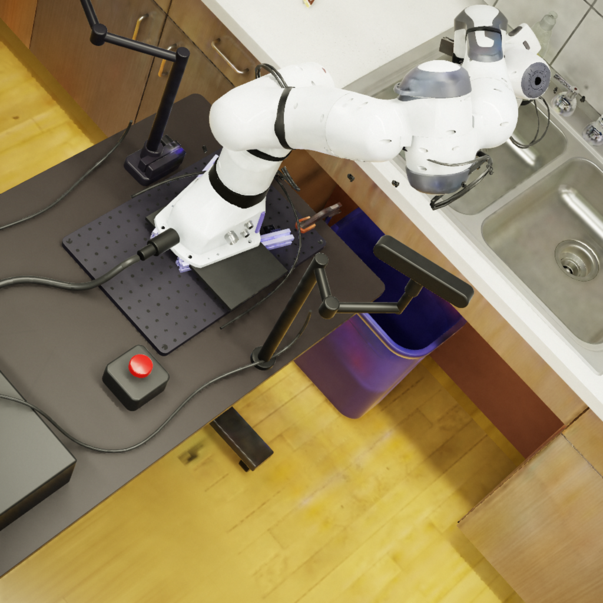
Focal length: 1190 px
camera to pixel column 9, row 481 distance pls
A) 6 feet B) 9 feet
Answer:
A
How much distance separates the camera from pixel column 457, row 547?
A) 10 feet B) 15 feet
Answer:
A
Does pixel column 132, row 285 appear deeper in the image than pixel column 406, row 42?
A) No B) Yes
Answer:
A
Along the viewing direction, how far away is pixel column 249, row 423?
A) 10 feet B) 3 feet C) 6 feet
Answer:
A
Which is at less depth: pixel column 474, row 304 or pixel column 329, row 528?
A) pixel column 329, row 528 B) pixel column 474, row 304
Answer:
B
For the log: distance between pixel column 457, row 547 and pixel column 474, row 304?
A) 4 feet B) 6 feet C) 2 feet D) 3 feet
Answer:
D
